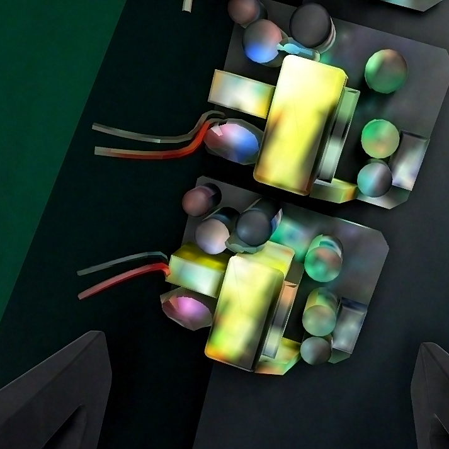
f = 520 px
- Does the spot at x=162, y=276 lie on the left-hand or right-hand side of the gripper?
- left
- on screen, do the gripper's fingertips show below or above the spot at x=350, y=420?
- above
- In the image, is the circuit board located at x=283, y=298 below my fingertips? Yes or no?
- no
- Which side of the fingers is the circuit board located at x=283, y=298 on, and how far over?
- 0.4 centimetres right
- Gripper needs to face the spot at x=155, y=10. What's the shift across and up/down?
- 2.6 centimetres left / 6.2 centimetres up
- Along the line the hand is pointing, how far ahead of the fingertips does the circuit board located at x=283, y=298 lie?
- ~0.6 centimetres
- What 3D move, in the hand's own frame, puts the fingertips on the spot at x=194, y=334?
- 2.0 centimetres left / 1.7 centimetres down / 2.6 centimetres forward
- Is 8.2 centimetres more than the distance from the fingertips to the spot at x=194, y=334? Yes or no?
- yes
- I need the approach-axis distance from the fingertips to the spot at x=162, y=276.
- ~3.2 centimetres
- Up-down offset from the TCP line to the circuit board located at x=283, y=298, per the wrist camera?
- 1.1 centimetres up
